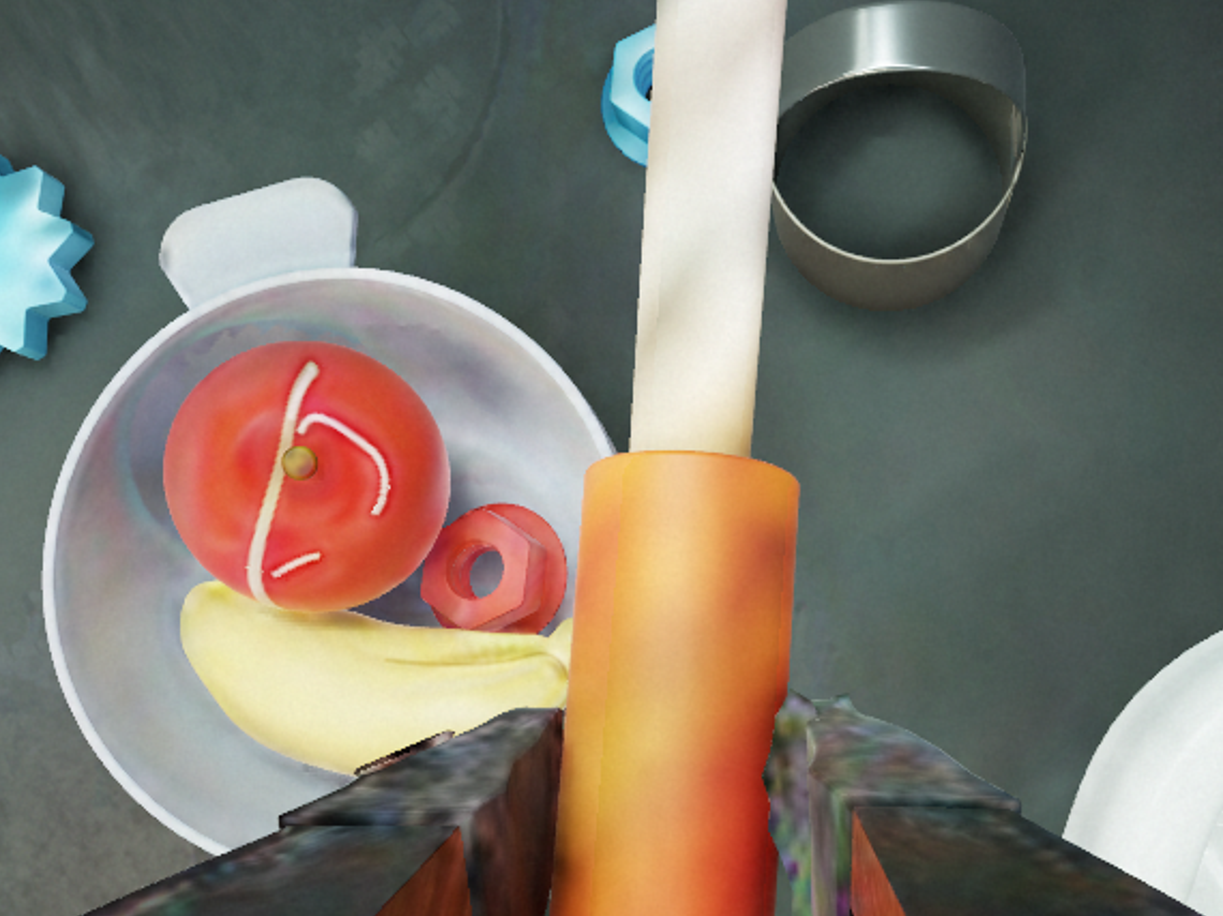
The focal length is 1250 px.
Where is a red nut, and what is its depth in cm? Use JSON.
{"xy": [522, 528], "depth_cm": 28.7}
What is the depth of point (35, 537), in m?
0.304
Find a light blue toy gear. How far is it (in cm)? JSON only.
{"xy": [33, 213], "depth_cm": 29.8}
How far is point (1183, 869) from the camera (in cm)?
16.8
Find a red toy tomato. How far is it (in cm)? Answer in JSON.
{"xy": [280, 430], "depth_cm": 23.8}
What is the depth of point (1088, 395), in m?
0.285
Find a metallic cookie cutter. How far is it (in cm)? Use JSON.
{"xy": [958, 52], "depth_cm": 21.8}
